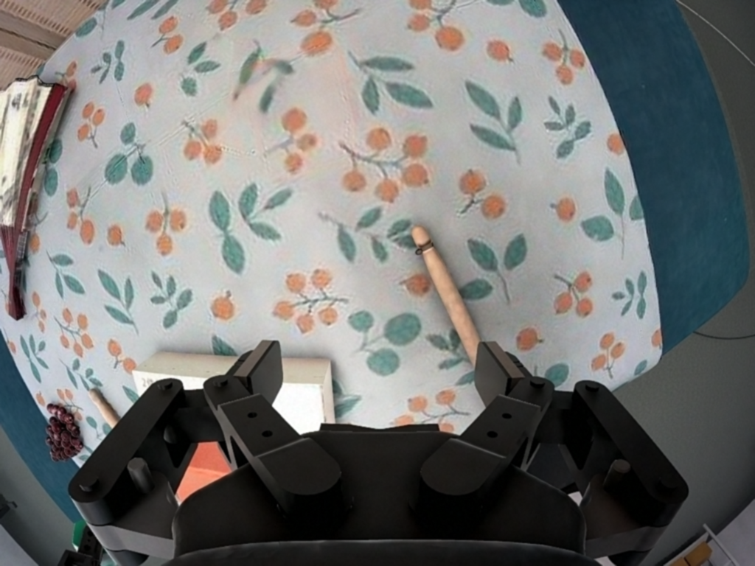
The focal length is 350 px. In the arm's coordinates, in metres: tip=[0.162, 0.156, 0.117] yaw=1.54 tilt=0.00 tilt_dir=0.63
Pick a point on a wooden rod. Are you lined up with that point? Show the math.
Wooden rod: at (458, 312)
Going straight down, the gripper lands at: (377, 280)
Gap right in the picture ≈ 0.072 m
Gap up in the picture ≈ -0.025 m
Picture right, in the arm's axes = (cos(yaw), sin(yaw)) = (cos(1.54), sin(1.54)) = (0.031, 1.000)
Picture up, in the arm's axes = (-sin(yaw), cos(yaw)) = (-1.000, 0.031)
Move = gap right · picture right + gap up · picture up = 0.072 · (0.031, 1.000) + (-0.025) · (-1.000, 0.031) = (0.027, 0.071) m
Target = tip + move = (0.162, 0.156) + (0.027, 0.071) = (0.189, 0.227) m
Length of the move = √(0.027² + 0.071²) = 0.076 m
Lined up (within 0.02 m)? 0.076 ≥ 0.02, so no
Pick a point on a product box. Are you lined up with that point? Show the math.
Product box: at (195, 359)
Going straight down, the gripper lands at: (377, 280)
Gap right in the picture ≈ -0.185 m
Gap up in the picture ≈ -0.082 m
Picture right, in the arm's axes = (cos(yaw), sin(yaw)) = (cos(1.54), sin(1.54)) = (0.031, 1.000)
Picture up, in the arm's axes = (-sin(yaw), cos(yaw)) = (-1.000, 0.031)
Move = gap right · picture right + gap up · picture up = -0.185 · (0.031, 1.000) + (-0.082) · (-1.000, 0.031) = (0.076, -0.188) m
Target = tip + move = (0.162, 0.156) + (0.076, -0.188) = (0.238, -0.032) m
Length of the move = √(0.076² + (-0.188)²) = 0.203 m
Lined up (within 0.02 m)? 0.203 ≥ 0.02, so no
